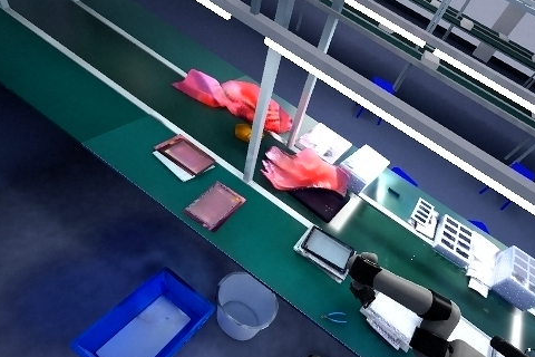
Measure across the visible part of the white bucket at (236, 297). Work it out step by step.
Actual size: about 36.2 cm
Edge pixels: (219, 282), (264, 327)
Size in the image = sqrt((264 - 219)^2 + (327 - 282)^2) = 64 px
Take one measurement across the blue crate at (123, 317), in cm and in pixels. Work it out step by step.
Actual size: about 41.2 cm
Edge pixels: (118, 303), (172, 356)
Size in the image = sqrt((172 - 118)^2 + (356 - 303)^2) = 76 px
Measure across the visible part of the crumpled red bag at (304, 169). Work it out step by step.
Actual size: about 52.1 cm
Edge pixels: (264, 165), (347, 174)
Size in the image = sqrt((347 - 264)^2 + (174 - 165)^2) = 83 px
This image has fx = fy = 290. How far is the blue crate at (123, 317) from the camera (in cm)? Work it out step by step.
Depth = focal length * actual size / size in the image = 290 * 41.2 / 76 = 157.2 cm
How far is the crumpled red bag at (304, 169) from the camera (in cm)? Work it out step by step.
Depth = focal length * actual size / size in the image = 290 * 52.1 / 83 = 182.0 cm
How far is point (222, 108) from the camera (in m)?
1.977
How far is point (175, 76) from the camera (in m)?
2.032
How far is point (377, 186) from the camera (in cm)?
198.2
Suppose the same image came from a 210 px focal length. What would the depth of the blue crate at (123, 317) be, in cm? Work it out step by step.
Depth = focal length * actual size / size in the image = 210 * 41.2 / 76 = 113.8 cm
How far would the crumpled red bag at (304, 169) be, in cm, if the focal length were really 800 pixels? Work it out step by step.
Depth = focal length * actual size / size in the image = 800 * 52.1 / 83 = 502.2 cm
